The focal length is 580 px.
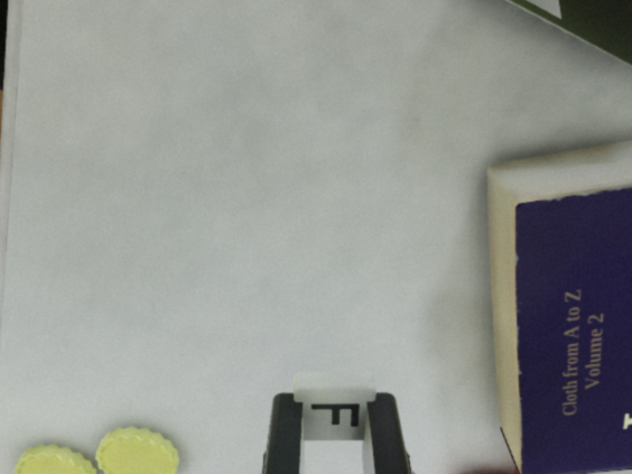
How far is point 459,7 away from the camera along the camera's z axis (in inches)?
5.65

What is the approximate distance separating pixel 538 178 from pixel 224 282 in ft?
0.324

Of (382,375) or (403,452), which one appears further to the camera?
(382,375)

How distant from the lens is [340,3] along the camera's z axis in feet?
0.473

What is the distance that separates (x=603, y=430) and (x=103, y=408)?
0.175 metres

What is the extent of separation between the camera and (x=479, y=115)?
0.156m

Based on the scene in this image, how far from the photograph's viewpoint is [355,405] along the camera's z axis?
0.133m

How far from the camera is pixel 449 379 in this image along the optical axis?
0.203m

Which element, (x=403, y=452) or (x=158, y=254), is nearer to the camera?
(x=403, y=452)

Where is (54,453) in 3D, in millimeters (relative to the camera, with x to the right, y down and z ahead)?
(-103, 86, 223)

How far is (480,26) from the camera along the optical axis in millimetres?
146

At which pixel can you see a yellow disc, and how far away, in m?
(146, 451), 0.221 m

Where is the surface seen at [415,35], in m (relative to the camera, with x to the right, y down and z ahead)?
(0.025, -0.050, 0.147)

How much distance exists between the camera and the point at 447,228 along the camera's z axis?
17.3cm

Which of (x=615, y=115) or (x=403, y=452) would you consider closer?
(x=403, y=452)

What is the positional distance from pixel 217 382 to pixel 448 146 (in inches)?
4.58

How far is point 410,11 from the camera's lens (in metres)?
0.145

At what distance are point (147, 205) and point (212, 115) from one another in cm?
3.5
